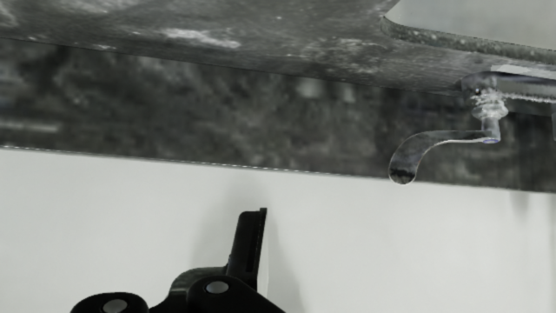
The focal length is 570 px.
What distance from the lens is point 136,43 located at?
522 millimetres

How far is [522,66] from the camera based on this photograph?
54.4 cm

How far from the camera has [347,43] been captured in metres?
0.50

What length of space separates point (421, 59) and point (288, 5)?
163mm

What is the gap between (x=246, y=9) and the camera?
0.45 metres

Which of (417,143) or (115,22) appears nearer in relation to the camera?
(115,22)

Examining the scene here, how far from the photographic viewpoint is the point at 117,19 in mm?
471

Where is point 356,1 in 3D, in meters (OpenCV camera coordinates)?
(0.059, -0.116, 0.425)

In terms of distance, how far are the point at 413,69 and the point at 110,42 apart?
29.1 centimetres

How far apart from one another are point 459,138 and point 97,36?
1.181ft

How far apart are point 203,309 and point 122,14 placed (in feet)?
1.31

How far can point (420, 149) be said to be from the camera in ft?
1.89

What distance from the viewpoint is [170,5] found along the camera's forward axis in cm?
44.3

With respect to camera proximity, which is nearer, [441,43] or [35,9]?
[35,9]

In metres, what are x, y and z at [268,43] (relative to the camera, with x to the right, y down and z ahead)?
(-0.008, -0.101, 0.511)

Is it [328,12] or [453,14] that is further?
[453,14]

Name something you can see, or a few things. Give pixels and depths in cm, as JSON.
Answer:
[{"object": "faucet handle", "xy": [417, 146], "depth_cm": 57.7}]

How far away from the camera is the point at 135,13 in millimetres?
459
